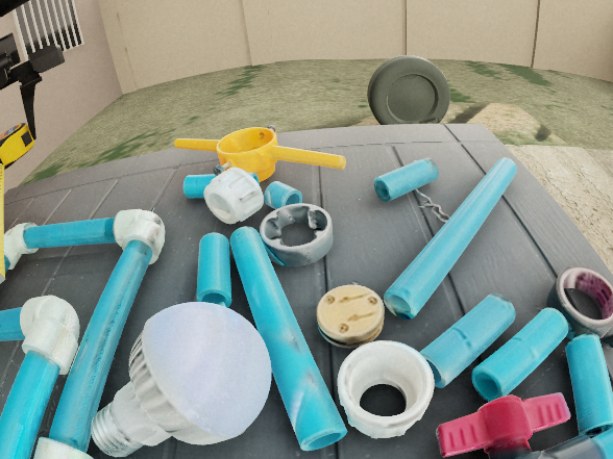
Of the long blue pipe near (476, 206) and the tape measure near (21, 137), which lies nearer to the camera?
The long blue pipe.
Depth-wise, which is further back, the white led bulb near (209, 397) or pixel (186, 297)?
Pixel (186, 297).
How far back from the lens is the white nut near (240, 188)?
245mm.
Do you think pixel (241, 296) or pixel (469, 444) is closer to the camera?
Pixel (469, 444).
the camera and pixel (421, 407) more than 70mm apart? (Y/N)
Y.
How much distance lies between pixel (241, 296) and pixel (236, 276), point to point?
18mm.
